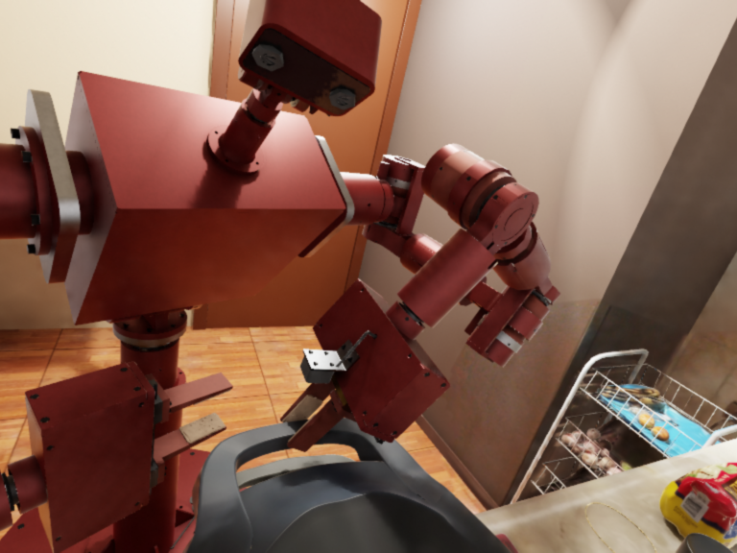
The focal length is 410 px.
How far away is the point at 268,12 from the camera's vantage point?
0.303m

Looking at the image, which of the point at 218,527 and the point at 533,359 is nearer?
the point at 218,527

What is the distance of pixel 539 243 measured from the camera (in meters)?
0.468

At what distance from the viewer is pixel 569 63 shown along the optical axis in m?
1.317

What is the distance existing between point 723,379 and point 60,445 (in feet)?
6.436

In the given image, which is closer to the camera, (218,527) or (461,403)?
(218,527)

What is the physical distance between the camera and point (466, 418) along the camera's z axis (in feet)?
5.594

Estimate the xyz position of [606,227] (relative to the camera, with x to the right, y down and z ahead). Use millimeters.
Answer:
(702, -147, 1219)

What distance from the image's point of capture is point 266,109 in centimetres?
42.4

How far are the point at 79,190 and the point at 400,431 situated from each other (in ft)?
1.285

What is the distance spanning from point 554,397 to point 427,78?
1.532 meters

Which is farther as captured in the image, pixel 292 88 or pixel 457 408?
pixel 457 408

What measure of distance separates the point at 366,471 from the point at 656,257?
50.74 inches

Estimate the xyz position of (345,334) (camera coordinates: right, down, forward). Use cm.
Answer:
(-2.2, 5.6, 39.8)

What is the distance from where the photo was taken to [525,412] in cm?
146.0

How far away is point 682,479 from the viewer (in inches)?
20.60

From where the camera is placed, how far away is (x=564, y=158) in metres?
1.331

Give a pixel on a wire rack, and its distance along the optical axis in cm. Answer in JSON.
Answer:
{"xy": [621, 434], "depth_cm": 140.0}
